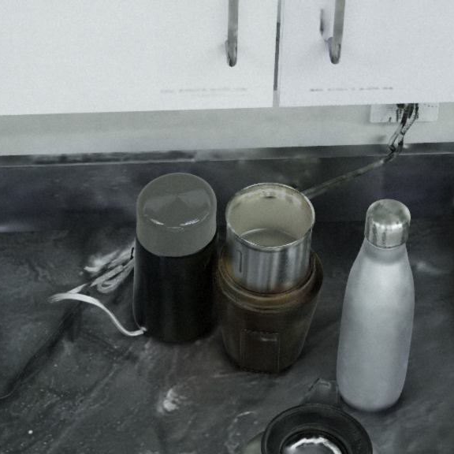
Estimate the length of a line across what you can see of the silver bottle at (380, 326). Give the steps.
Physical size: about 7.0 cm
Opposite edges: (341, 322), (412, 330)
Apparent size = sqrt((412 - 341)^2 + (330 - 322)^2) = 71 px
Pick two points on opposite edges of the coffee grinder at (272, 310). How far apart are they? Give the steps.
Physical size: about 9.8 cm
Opposite edges: (216, 306), (313, 313)
Apparent size = sqrt((313 - 216)^2 + (313 - 306)^2) = 97 px
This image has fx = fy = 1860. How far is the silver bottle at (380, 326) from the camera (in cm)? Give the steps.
Depth = focal length * physical size / apparent size = 1860 * 7.0 / 71 = 183.4 cm
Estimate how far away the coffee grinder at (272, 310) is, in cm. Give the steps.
Depth = focal length * physical size / apparent size = 1860 * 9.8 / 97 = 187.9 cm
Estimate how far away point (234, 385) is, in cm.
192.6
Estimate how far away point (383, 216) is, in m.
1.73
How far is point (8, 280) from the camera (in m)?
2.02
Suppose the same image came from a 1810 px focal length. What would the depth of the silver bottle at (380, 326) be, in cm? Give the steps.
Depth = focal length * physical size / apparent size = 1810 * 7.0 / 71 = 178.5 cm
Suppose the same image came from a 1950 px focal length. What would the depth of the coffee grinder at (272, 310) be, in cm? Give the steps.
Depth = focal length * physical size / apparent size = 1950 * 9.8 / 97 = 197.0 cm
